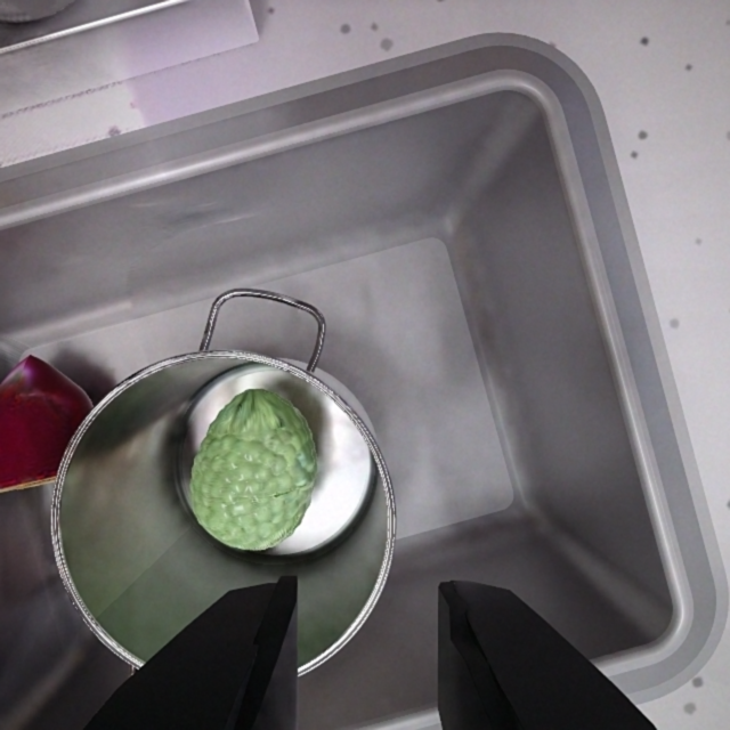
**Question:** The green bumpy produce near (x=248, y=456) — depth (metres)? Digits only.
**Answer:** 0.135

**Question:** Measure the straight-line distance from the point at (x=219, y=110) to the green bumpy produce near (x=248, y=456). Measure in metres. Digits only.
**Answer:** 0.099

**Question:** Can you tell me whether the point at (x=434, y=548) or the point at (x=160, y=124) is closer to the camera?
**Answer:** point at (x=160, y=124)

